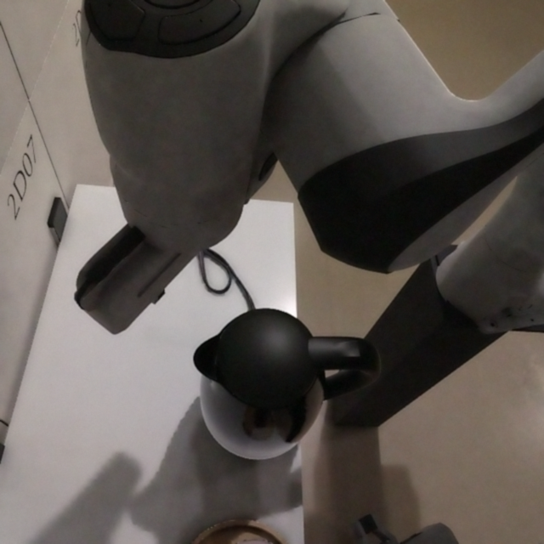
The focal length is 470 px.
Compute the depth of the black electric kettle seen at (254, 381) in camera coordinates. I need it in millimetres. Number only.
479
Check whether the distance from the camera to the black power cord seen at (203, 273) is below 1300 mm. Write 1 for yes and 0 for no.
1
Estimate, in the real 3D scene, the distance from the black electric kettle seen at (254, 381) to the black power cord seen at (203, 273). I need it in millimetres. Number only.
343
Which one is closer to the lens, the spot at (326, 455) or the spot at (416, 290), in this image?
spot at (416, 290)
